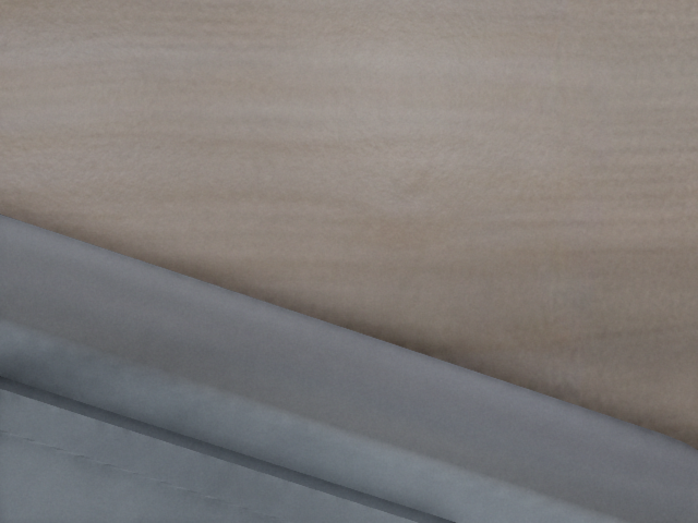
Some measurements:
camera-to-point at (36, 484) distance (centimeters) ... 9.0
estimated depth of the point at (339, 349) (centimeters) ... 14.4
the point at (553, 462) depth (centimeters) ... 11.4
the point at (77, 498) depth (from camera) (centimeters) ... 9.0
